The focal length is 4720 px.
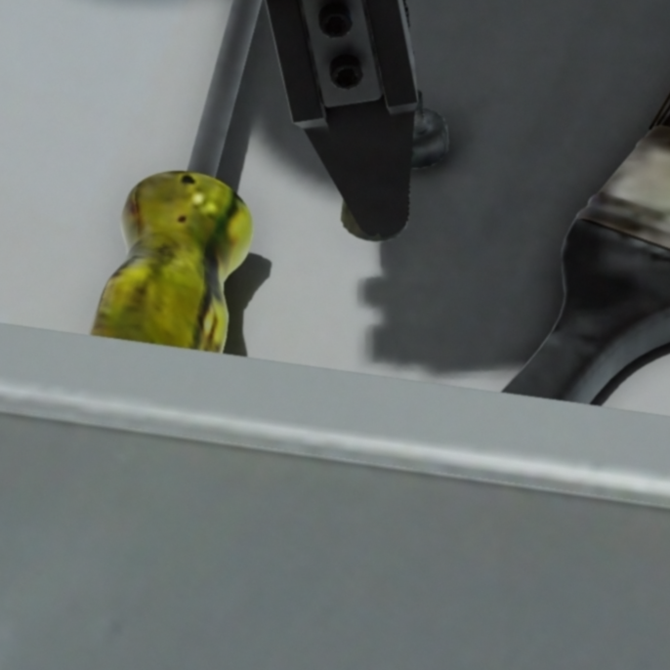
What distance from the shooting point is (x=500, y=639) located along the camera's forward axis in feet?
1.906

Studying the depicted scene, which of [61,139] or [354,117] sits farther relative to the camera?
[61,139]

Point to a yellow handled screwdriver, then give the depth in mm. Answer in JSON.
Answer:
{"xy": [152, 285], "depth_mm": 776}

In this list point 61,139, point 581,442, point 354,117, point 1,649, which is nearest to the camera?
point 581,442

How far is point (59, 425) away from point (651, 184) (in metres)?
0.247

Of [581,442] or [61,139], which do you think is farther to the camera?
[61,139]

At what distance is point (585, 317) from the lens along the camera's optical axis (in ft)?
2.568

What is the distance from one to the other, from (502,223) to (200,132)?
5.5 cm

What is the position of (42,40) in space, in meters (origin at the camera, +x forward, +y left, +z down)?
(0.862, 0.053, -0.054)

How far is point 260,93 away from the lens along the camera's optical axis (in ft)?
2.776

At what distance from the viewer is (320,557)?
1.902ft

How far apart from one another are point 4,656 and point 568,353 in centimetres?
18.9

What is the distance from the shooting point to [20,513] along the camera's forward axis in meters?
0.590

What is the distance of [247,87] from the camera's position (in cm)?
84.8

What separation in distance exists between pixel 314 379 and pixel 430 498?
2.2cm

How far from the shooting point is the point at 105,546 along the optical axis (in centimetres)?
59.0

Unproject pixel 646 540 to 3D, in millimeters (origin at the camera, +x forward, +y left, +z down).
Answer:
(561, -37, 24)

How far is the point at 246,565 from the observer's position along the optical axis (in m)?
0.585
